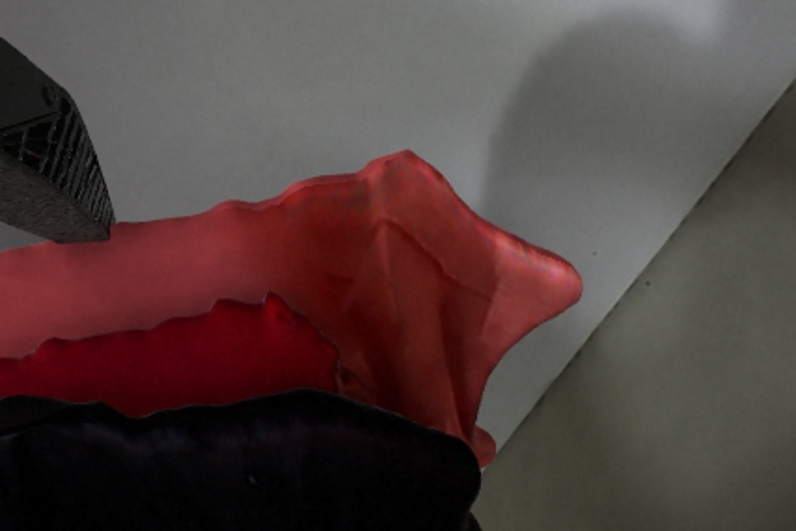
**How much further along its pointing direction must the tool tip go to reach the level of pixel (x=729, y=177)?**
The gripper's remaining advance to be level with pixel (x=729, y=177) is 0.027 m.

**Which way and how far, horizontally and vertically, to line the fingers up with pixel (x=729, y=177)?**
To center pixel (x=729, y=177) on the tool axis, the gripper moves 0.205 m to the right and 0.075 m up.

